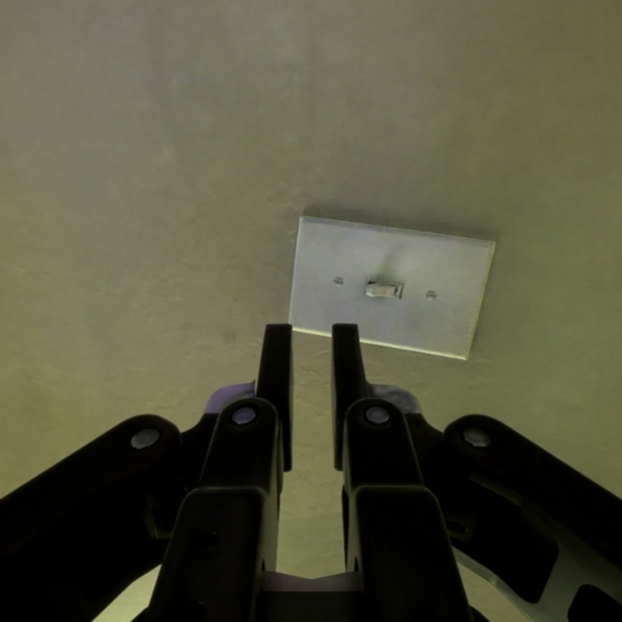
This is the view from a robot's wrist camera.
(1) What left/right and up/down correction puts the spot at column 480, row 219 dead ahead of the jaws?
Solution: right 10.5 cm, up 0.2 cm
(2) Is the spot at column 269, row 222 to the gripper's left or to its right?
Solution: left
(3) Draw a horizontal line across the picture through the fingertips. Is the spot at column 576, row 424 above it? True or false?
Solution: false
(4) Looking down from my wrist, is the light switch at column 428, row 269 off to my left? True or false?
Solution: false
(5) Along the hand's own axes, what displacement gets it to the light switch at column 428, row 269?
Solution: right 7.6 cm, down 2.9 cm, forward 14.7 cm
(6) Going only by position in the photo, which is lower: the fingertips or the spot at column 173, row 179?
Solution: the fingertips
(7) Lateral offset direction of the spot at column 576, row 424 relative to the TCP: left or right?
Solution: right
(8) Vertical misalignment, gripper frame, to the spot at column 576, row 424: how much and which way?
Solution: down 12.8 cm
